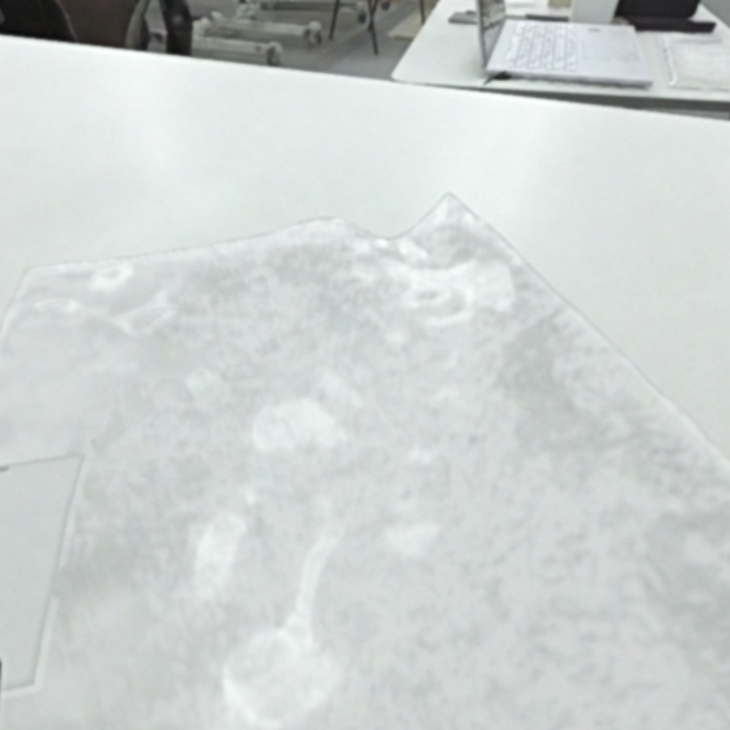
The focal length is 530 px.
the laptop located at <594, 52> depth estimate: 34 inches
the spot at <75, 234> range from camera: 10 inches
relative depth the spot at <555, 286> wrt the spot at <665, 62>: -26 inches
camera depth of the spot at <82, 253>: 9 inches
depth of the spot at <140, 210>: 10 inches
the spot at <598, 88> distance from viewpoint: 31 inches
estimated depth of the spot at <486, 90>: 31 inches
